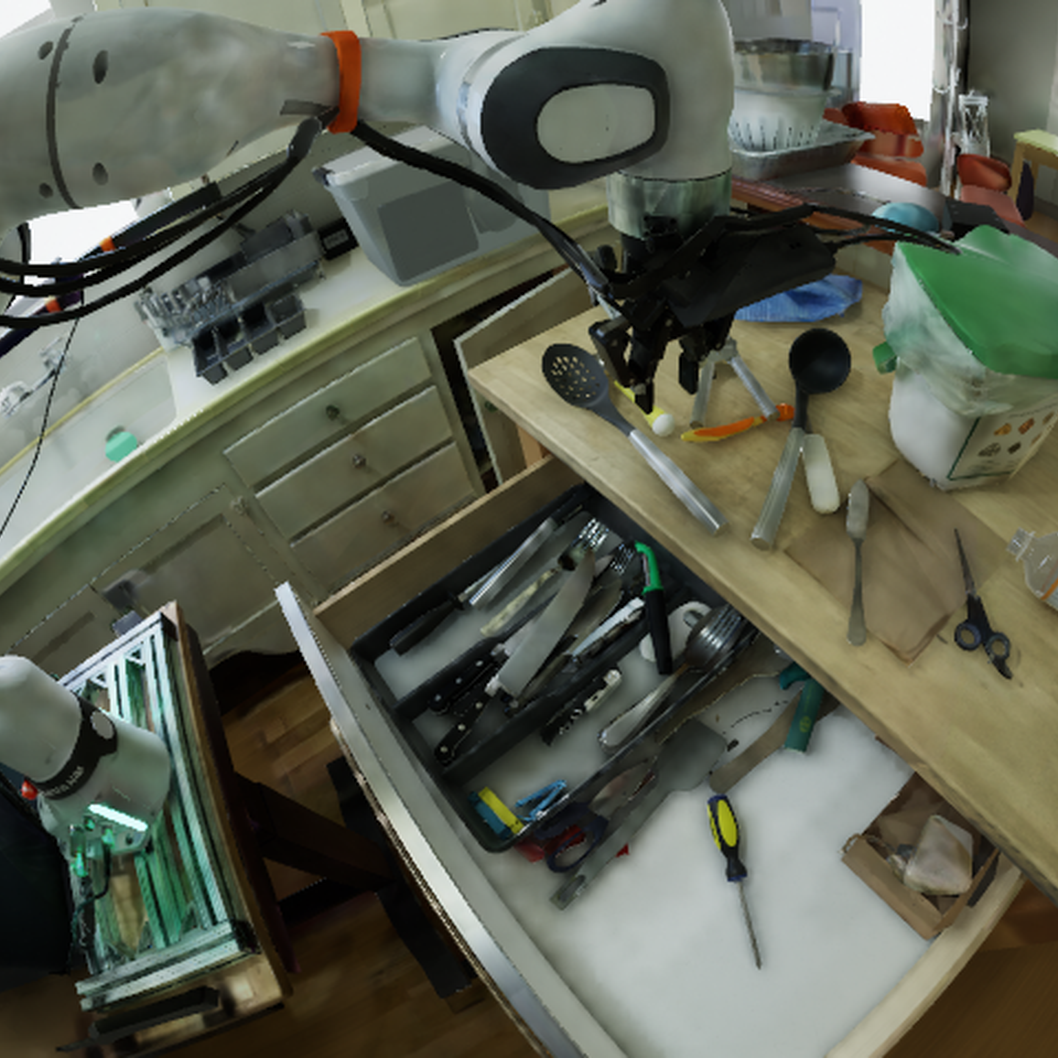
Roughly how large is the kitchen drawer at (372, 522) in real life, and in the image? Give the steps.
Physical span ≈ 45.4 cm
Opposite edges: (306, 566), (462, 465)
Span in pixels = √((462 − 306)² + (566 − 465)²) = 186 px
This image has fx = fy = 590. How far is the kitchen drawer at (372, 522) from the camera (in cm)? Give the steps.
Distance = focal length × physical span ÷ span in pixels = 590 × 45.4 ÷ 186 = 144.0 cm
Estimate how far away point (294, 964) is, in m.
0.484
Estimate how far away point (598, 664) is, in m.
0.692
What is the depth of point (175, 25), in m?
0.158
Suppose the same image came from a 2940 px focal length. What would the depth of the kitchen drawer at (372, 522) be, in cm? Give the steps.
Distance = focal length × physical span ÷ span in pixels = 2940 × 45.4 ÷ 186 = 717.6 cm
